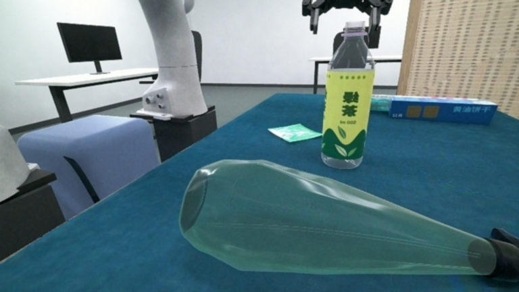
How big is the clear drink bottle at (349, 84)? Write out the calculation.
True size ≈ 21.0 cm
Opposite edges: (343, 168), (354, 20)
Apparent size = √((354 − 343)² + (168 − 20)²) = 148 px
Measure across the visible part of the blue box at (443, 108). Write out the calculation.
True size ≈ 6.1 cm
Opposite edges: (442, 122), (444, 98)
Apparent size = √((444 − 442)² + (122 − 98)²) = 24 px
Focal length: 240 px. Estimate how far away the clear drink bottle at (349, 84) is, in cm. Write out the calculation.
Depth = focal length × true size / apparent size = 240 × 21.0 / 148 = 34.1 cm
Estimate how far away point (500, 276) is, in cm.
18.4
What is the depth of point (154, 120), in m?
0.730
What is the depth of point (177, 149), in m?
0.739
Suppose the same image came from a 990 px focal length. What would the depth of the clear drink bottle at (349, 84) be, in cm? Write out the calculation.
Depth = focal length × true size / apparent size = 990 × 21.0 / 148 = 140.5 cm
